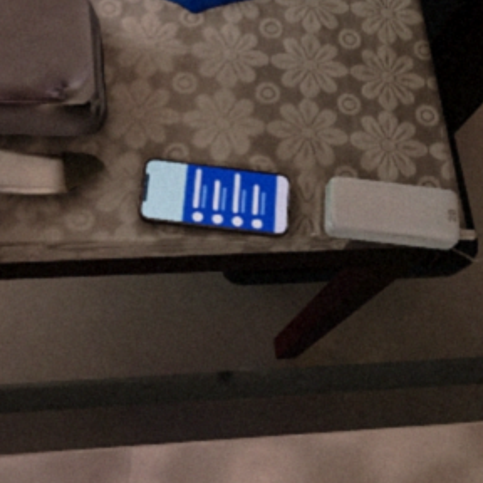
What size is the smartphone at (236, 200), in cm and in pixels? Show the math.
Real size ≈ 16.7 cm
Edge pixels: (141, 189), (289, 206)
Size in pixels = √((289 − 141)² + (206 − 189)²) = 149 px
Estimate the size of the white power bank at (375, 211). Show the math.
Real size ≈ 15.2 cm
Edge pixels: (325, 205), (459, 221)
Size in pixels = √((459 − 325)² + (221 − 205)²) = 135 px
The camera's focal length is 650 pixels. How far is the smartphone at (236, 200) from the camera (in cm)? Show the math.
Distance from the camera = focal length × real size / size in pixels = 650 × 16.7 / 149 = 72.9 cm
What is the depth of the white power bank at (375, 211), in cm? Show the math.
Distance from the camera = focal length × real size / size in pixels = 650 × 15.2 / 135 = 73.2 cm
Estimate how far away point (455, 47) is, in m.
1.03
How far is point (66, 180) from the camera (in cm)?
70.9
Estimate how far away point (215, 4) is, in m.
0.82
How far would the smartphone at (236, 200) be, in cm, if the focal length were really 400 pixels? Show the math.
Distance from the camera = focal length × real size / size in pixels = 400 × 16.7 / 149 = 44.8 cm
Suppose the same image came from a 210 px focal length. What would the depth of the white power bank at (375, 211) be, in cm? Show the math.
Distance from the camera = focal length × real size / size in pixels = 210 × 15.2 / 135 = 23.6 cm
